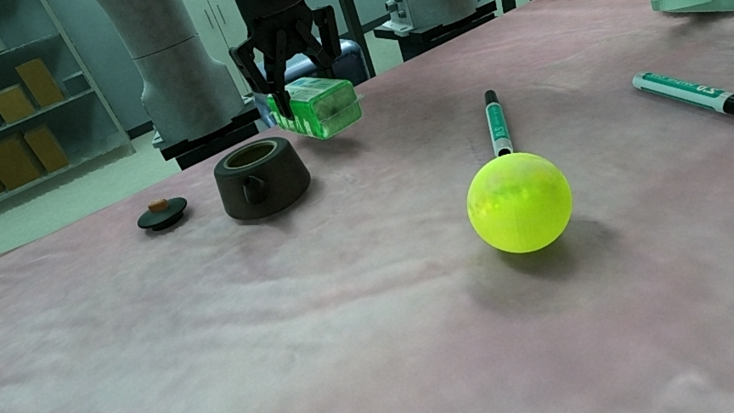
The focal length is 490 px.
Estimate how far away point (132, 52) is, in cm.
75.1
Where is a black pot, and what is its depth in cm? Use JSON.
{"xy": [252, 190], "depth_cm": 46.8}
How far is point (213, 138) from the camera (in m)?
0.811
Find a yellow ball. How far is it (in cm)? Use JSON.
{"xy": [523, 221], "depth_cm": 30.2}
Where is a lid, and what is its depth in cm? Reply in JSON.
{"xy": [166, 217], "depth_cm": 55.6}
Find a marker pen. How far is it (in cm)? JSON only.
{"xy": [683, 93], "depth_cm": 43.3}
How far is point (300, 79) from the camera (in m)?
0.648
